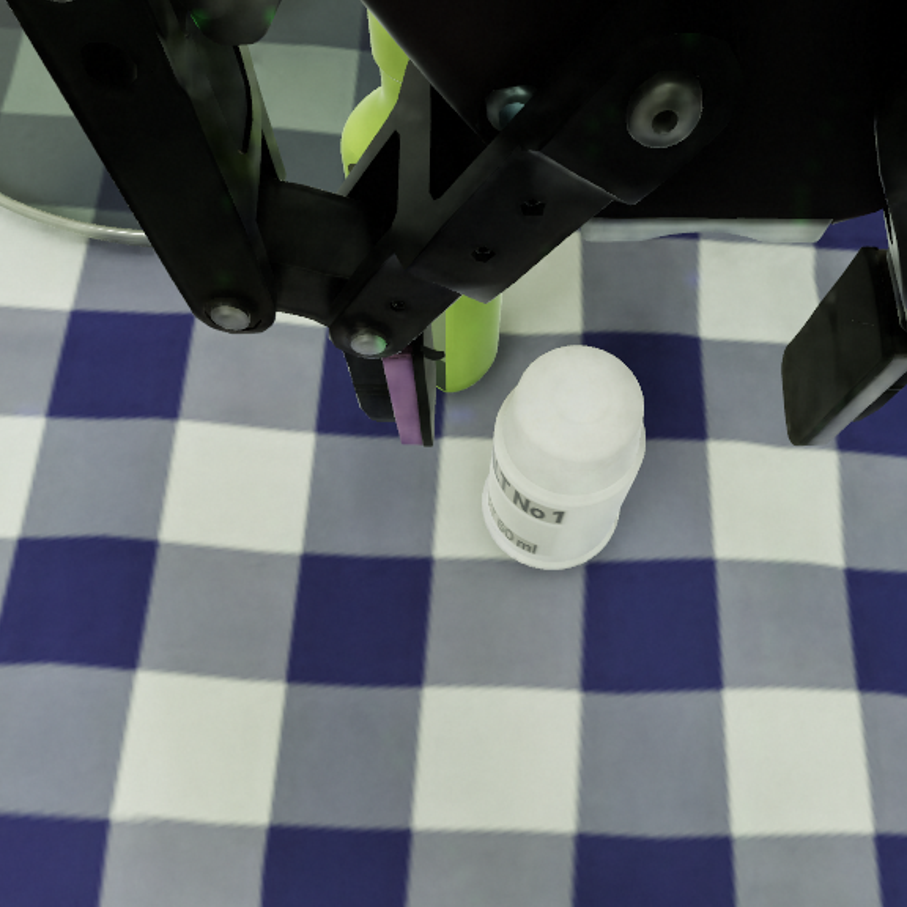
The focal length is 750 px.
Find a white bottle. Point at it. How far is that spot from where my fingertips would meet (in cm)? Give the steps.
Where the fingertips would meet: pixel (603, 424), depth ≈ 16.8 cm
White bottle: pixel (566, 477), depth ≈ 18.1 cm
Forward = object depth - fingertip depth = 18.1 - 16.8 = 1.3 cm
Right of the fingertips ≈ -0.7 cm
Down from the fingertips ≈ 1.0 cm
Total distance = √(forward² + right² + down²) = √(1.3² + (-0.7)² + 1.0²) = 1.8 cm
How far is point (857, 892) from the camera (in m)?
0.214
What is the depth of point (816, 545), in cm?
24.3
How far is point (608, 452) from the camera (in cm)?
17.4
